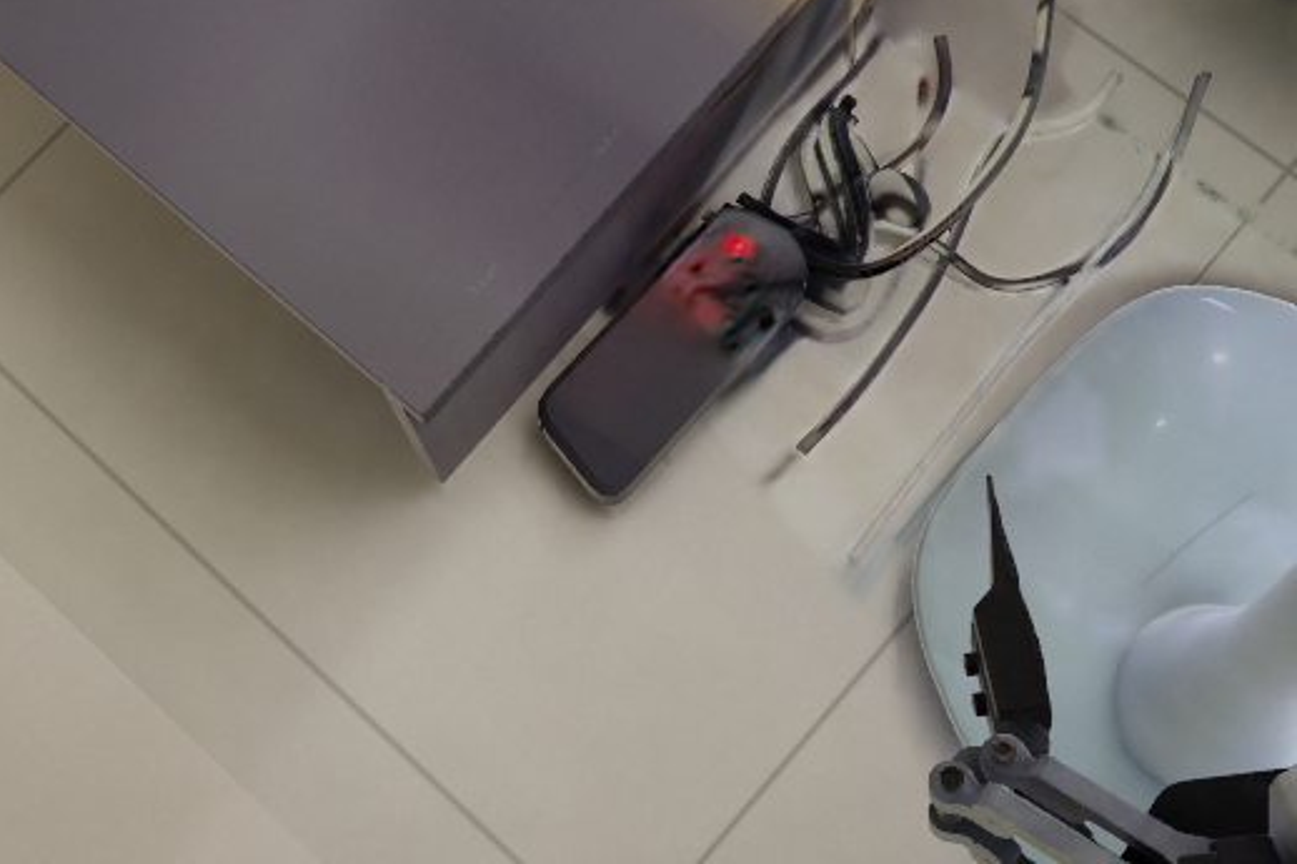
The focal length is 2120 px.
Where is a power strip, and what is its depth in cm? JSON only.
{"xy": [749, 296], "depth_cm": 124.8}
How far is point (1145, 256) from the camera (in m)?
1.261
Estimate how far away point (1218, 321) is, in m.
1.204
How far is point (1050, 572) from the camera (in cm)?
115.3
